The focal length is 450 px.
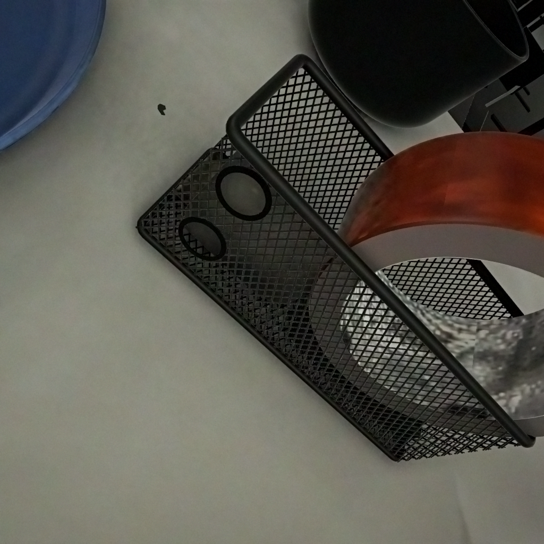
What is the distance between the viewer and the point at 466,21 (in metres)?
0.222

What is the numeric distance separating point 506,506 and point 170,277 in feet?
0.708

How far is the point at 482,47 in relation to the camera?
0.761 feet

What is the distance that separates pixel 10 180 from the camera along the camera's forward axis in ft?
0.449

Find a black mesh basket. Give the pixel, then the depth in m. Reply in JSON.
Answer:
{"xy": [454, 364], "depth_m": 0.140}

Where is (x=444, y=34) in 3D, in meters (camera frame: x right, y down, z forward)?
(0.089, -0.122, 0.229)

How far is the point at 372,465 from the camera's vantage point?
7.37 inches

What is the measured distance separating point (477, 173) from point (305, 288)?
2.55 inches

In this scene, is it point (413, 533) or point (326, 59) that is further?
point (326, 59)

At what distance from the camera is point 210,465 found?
0.143 meters

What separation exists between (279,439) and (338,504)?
3.5cm

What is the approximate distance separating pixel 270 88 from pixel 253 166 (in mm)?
29

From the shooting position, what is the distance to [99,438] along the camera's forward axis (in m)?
0.126

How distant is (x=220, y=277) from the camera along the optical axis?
0.570 ft

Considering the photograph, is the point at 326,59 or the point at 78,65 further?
the point at 326,59

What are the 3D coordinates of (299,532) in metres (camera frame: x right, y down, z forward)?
(0.010, 0.090, 0.155)

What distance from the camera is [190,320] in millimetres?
158

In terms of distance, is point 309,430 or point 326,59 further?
point 326,59
